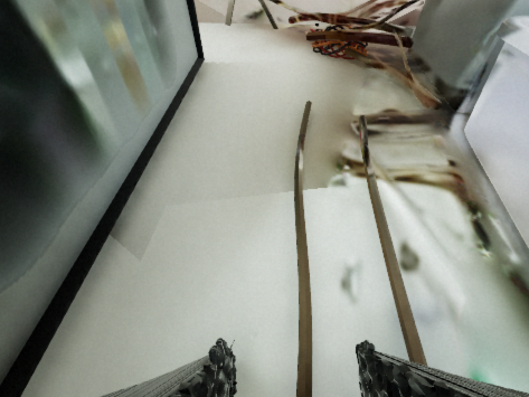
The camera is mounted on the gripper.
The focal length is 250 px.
sideways move needed to align with the bundle wire at (377, 65)? 9.3 cm to the right, roughly.
What distance separates the bundle wire at (377, 65) from the camera? That's 23.7 cm.
Along the approach axis only, how far from the fingertips to point (489, 36)? Around 7.6 cm forward.
